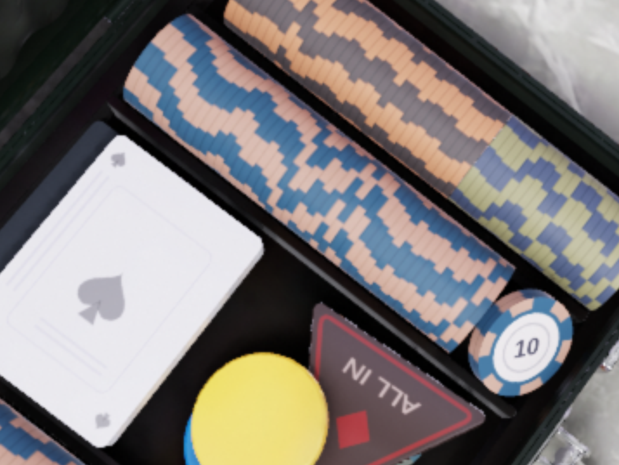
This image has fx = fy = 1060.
In the actual world, the white card deck located at (x=134, y=226) is how far from point (x=285, y=292)?
=> 6.1 cm
The white card deck located at (x=134, y=226) — depth?
=> 37.4 cm
Determine the distance from point (x=219, y=243) to point (x=396, y=337).
=> 7.6 cm
how far between point (x=571, y=245) and point (x=439, y=80)
=> 7.4 cm
How far away does point (x=285, y=292) sit from the point where this was shot?
=> 39.7 cm
what is distance of point (x=571, y=245) to the camera
=> 36.4 cm
Camera distance of point (x=552, y=210)?
=> 36.4 cm
How much distance separates the camera from point (x=219, y=243)?
=> 37.3 cm
